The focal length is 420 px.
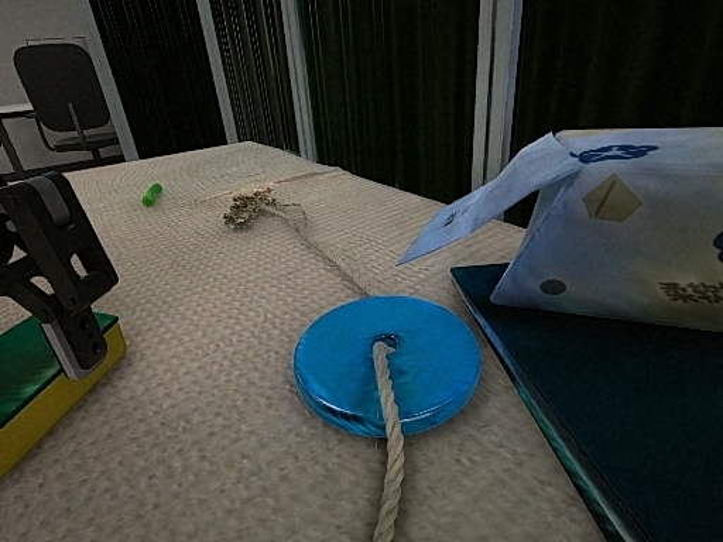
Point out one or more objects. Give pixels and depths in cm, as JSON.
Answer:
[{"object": "knotted rope", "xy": [390, 514], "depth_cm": 15.7}, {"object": "blue disc", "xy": [329, 363], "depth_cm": 22.7}]

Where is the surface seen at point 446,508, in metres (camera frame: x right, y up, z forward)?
(0.034, -0.094, 0.166)

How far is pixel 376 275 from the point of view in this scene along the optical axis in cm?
34.5

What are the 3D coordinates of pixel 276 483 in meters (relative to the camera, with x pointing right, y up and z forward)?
(-0.037, -0.092, 0.182)

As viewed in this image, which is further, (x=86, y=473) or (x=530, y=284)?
(x=530, y=284)

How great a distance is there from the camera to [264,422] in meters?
0.21

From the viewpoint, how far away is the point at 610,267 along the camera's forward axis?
0.23 m

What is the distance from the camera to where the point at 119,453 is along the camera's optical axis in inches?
7.99

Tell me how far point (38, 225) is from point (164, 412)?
4.42 inches

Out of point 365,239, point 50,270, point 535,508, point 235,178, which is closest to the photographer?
point 535,508

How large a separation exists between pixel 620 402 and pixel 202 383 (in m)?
0.22

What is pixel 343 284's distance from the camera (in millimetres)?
336

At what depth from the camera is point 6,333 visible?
257 millimetres

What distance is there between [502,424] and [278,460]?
4.20 inches

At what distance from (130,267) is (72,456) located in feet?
0.76

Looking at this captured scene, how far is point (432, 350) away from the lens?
22.8cm

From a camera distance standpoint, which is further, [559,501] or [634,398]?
[634,398]

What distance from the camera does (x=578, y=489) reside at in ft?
0.55
